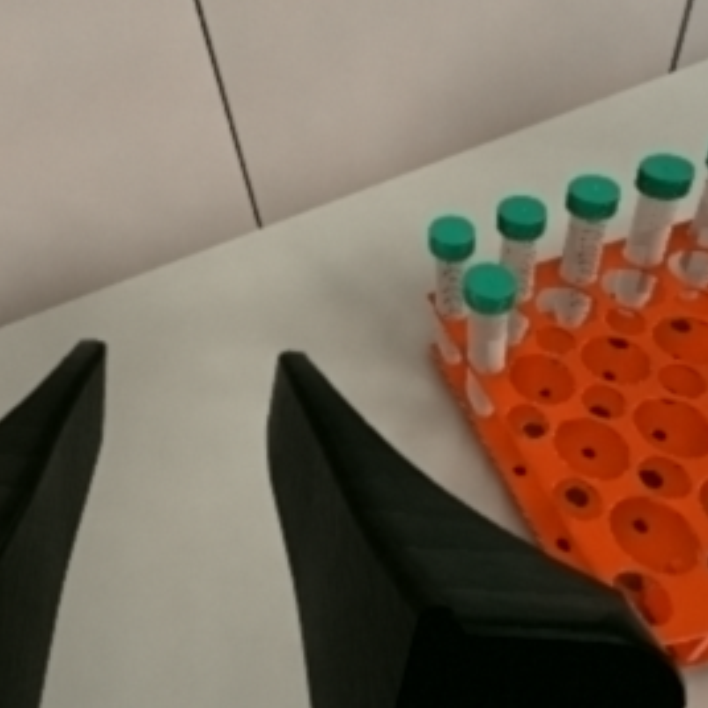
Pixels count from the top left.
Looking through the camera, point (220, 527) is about 36.1 cm away.
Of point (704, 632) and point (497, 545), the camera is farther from point (704, 632).
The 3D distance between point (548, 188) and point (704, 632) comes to 31.5 cm.
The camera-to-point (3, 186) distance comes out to 38.8 cm.
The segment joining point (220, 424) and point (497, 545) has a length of 33.7 cm.
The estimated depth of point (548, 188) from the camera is 49.7 cm.
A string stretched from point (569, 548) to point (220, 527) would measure 17.5 cm.
